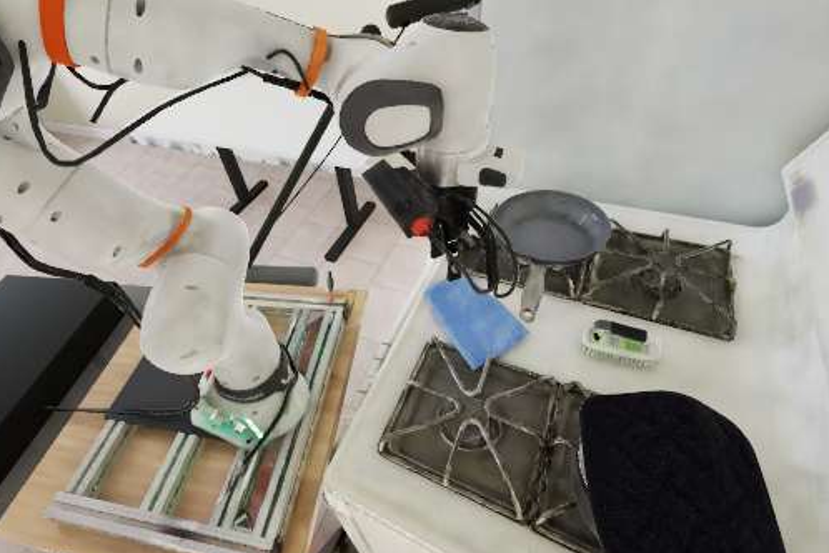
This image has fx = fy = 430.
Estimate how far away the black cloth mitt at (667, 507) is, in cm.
42.3
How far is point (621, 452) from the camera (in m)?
0.452
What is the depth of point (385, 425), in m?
0.665
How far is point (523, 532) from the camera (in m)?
0.540
